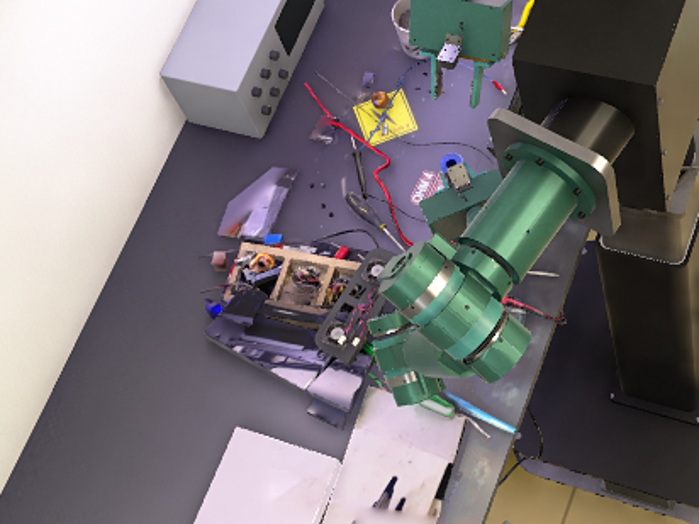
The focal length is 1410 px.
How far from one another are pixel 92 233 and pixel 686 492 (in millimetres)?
1143

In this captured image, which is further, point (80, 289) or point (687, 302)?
point (80, 289)

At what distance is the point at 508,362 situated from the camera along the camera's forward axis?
4.932 feet

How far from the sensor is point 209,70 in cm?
246.3

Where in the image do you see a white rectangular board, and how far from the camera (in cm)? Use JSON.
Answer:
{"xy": [382, 460], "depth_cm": 222.3}

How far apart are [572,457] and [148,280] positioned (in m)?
0.838

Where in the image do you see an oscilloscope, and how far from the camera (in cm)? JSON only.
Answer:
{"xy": [251, 50], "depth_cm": 246.1}

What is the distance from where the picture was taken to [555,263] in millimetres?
2316

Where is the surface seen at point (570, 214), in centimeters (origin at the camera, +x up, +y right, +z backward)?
(5.4, 25.1, -159.9)

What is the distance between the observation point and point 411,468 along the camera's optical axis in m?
2.205

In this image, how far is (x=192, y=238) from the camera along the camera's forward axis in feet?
8.218

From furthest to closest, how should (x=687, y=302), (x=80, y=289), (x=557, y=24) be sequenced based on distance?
(x=80, y=289)
(x=687, y=302)
(x=557, y=24)

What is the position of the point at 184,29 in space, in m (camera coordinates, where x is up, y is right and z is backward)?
(0.418, -0.298, -2.519)

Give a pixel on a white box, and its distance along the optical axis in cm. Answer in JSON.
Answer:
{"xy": [236, 514], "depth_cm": 221.6}

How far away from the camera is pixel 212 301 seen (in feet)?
7.840

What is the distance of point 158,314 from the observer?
2450mm

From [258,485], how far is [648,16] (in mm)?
1046

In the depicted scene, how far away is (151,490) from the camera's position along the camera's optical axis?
90.58 inches

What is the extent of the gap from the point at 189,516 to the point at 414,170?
0.707 meters
